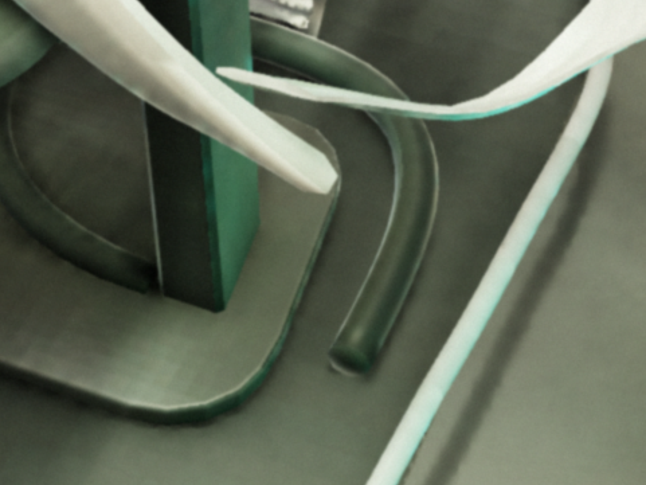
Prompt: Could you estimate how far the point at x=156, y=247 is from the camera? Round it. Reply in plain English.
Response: Looking through the camera, the point at x=156, y=247 is about 25 inches away.

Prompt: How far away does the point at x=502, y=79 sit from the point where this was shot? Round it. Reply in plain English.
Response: By my estimate, the point at x=502, y=79 is 28 inches from the camera.

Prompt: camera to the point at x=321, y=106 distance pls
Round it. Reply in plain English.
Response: Looking through the camera, the point at x=321, y=106 is about 28 inches away.

